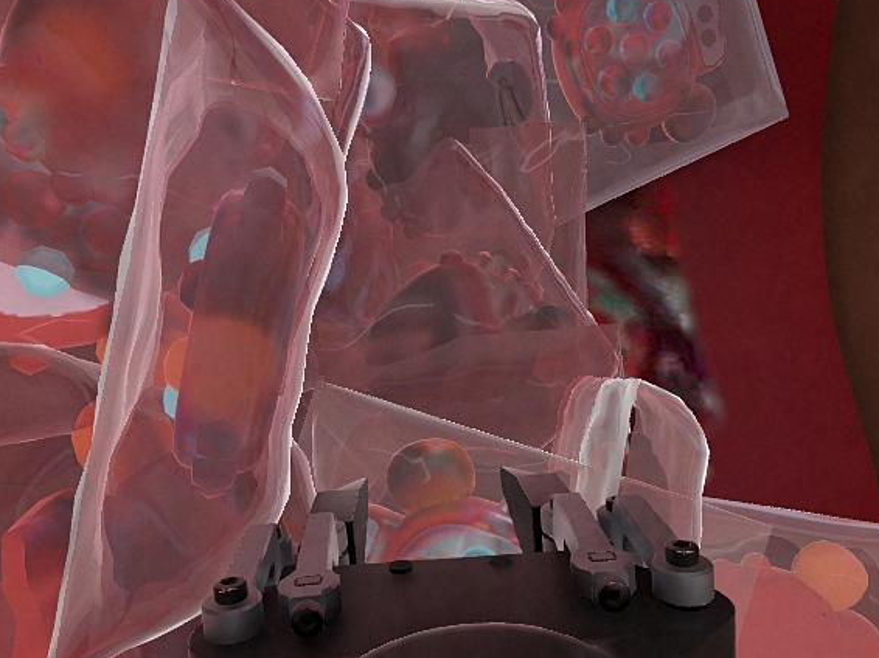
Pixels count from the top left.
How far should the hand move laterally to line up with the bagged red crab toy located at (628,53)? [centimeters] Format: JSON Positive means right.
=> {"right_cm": 10.5}
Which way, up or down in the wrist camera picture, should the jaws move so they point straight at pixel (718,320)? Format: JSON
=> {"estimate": "up"}
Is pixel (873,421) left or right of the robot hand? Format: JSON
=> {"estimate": "right"}
